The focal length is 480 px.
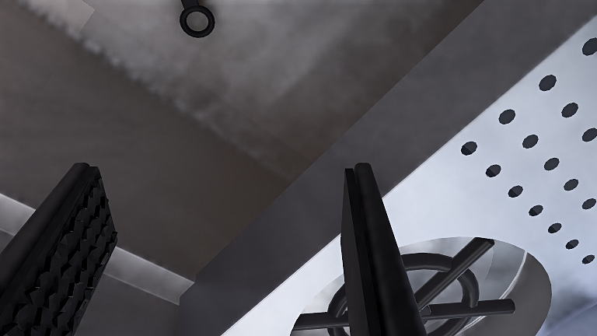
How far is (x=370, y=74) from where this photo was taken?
35.0 cm

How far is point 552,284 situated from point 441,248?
0.160 feet

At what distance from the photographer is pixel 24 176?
20.3 cm

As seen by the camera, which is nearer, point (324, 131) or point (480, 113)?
point (480, 113)

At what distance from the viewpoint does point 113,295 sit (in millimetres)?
218

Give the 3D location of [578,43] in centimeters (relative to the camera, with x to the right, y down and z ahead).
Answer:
(8.1, -3.6, 13.9)

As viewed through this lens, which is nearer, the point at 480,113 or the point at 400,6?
the point at 480,113

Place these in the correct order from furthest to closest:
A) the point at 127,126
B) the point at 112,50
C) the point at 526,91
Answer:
the point at 112,50, the point at 127,126, the point at 526,91

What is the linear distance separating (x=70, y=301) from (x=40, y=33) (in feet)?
0.771

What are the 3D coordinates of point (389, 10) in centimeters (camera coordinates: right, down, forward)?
(6.1, -10.6, 32.4)

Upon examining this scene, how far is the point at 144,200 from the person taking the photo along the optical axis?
0.816 feet

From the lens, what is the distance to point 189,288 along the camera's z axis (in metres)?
0.235

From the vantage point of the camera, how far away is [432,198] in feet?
0.547

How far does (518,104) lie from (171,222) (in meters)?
0.175

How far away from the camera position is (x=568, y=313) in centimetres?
22.1

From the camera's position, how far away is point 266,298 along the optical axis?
0.185 m

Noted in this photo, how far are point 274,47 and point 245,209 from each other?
0.363 ft
